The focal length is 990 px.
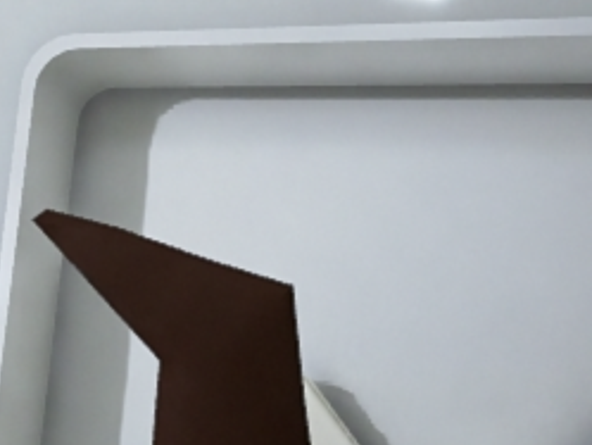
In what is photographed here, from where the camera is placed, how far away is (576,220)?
0.302 m

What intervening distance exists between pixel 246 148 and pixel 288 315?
207mm

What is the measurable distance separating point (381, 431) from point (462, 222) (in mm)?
65

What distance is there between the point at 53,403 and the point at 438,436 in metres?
0.119

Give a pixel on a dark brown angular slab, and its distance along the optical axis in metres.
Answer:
[238,405], 0.117 metres

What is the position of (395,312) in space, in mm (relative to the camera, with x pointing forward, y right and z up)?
(305, 28, -27)

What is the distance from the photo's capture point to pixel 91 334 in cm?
31.8

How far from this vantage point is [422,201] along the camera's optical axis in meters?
0.310

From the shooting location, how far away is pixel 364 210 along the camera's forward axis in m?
0.312

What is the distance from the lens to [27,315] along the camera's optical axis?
29.8cm

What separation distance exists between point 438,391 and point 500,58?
0.306 ft

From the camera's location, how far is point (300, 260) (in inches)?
12.31

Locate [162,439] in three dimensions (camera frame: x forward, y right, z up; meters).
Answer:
(0.118, -0.016, -0.026)

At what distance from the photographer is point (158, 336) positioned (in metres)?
0.115

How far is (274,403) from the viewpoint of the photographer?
0.389 ft
